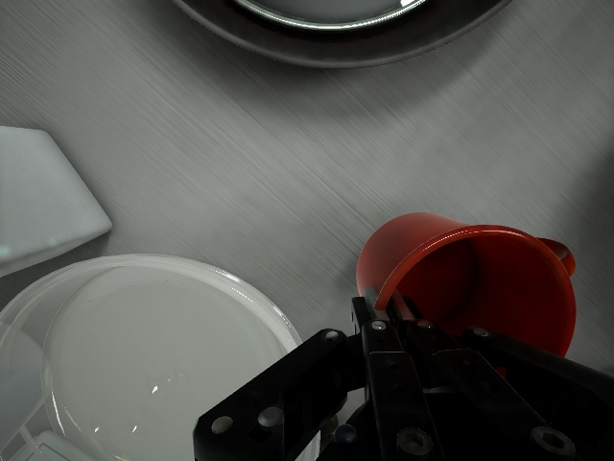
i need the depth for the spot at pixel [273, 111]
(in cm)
It's about 25.9 centimetres away.
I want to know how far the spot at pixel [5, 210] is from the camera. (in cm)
Looks like 20.2 centimetres.
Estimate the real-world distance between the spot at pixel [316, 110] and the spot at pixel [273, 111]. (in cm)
3.4 centimetres
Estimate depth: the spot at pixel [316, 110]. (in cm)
25.8 centimetres.
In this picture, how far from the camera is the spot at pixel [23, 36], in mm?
Approximately 254 millimetres.
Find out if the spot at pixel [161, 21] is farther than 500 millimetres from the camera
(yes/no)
No.
